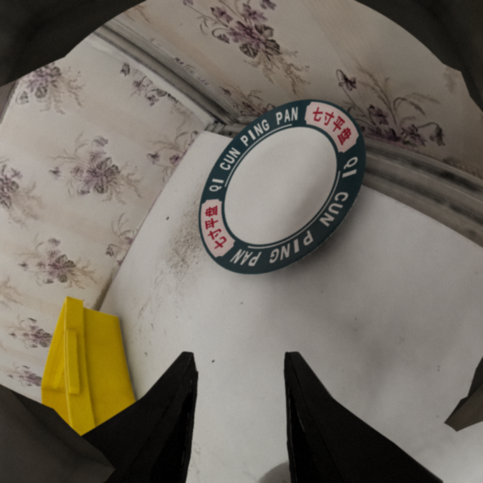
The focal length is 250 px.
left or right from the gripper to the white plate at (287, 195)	Right
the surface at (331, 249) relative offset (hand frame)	0.064 metres to the right, 0.010 metres up and 0.088 metres forward
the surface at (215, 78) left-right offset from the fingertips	0.047 metres to the left
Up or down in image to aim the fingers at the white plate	Up
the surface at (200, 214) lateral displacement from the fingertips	0.047 metres to the left
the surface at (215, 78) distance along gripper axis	0.335 metres
